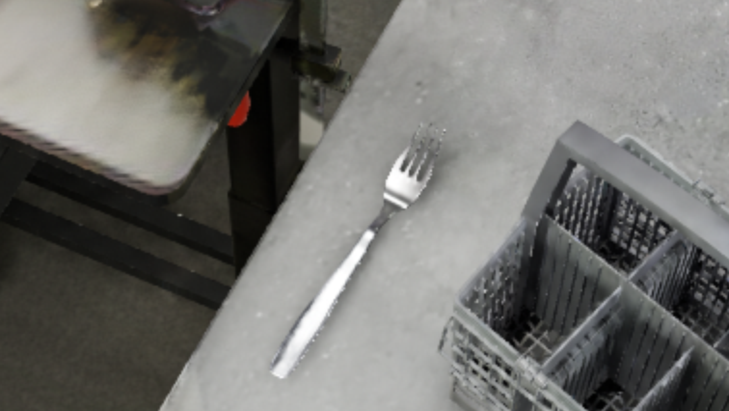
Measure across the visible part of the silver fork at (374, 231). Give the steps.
Real span ≈ 17.9 cm
Edge pixels: (282, 378), (435, 134)
Span in pixels = √((435 − 282)² + (378 − 134)²) = 288 px
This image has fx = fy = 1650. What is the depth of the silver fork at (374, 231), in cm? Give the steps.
Depth = focal length × real span ÷ span in pixels = 1650 × 17.9 ÷ 288 = 102.6 cm
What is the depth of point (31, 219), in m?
1.920
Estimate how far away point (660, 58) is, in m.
1.099
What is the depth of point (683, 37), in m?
1.110
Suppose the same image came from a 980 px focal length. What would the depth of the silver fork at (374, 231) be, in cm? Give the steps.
Depth = focal length × real span ÷ span in pixels = 980 × 17.9 ÷ 288 = 60.9 cm
